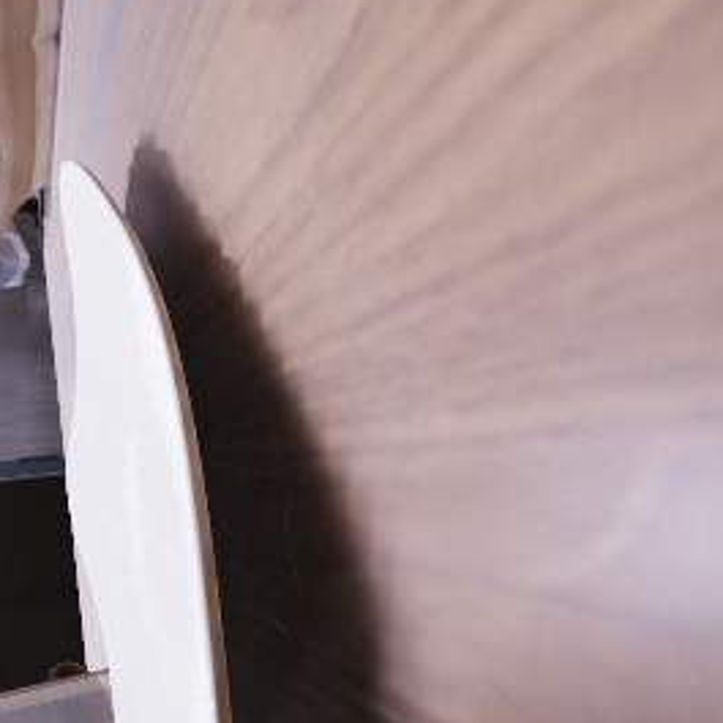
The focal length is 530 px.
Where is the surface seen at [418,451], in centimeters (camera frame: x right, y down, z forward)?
(0.4, 1.2, 6.6)

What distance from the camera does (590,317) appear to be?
0.166ft

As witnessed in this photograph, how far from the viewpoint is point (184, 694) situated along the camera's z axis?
0.456 feet

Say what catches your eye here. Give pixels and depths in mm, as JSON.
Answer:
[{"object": "white plate", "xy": [132, 604], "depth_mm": 201}]

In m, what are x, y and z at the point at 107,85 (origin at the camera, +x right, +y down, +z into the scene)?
(-0.106, -0.105, 0.209)

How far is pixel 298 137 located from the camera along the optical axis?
0.088 meters

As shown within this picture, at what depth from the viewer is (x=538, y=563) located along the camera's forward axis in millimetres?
53

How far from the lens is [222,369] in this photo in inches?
4.64

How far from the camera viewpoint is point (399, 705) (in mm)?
68

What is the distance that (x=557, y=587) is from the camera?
5.2cm

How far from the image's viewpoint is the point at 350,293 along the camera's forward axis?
77 millimetres

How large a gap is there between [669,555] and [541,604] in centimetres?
1.3

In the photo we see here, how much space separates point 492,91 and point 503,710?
6.0 centimetres
